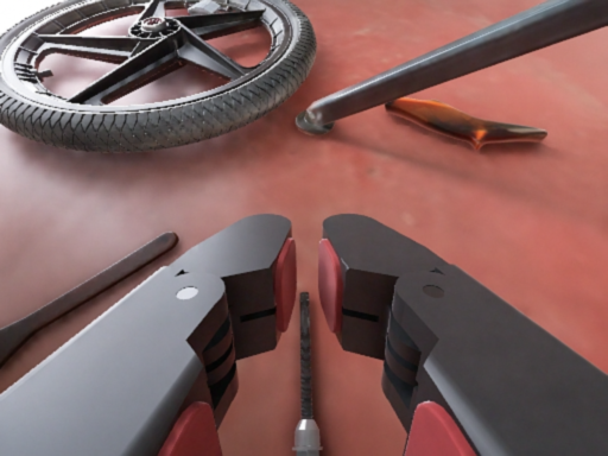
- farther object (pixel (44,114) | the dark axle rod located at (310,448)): Pixel (44,114).
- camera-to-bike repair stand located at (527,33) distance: 0.232 m.
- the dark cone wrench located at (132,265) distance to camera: 0.278 m.
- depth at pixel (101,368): 0.063 m.
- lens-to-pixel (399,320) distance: 0.085 m.
